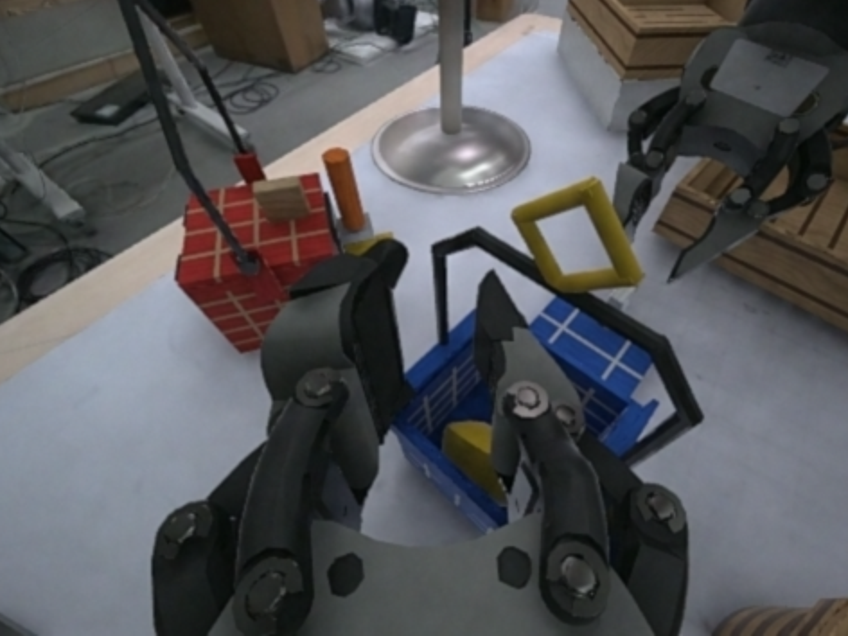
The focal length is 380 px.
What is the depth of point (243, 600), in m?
0.051
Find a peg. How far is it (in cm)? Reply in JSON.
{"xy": [351, 196], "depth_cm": 20.0}
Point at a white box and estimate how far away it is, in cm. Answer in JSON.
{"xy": [600, 96], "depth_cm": 38.2}
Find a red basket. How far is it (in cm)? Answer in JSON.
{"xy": [232, 252], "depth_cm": 16.7}
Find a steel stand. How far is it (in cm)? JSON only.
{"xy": [408, 151], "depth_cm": 33.6}
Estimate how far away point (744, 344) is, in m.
0.237
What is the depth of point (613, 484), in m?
0.081
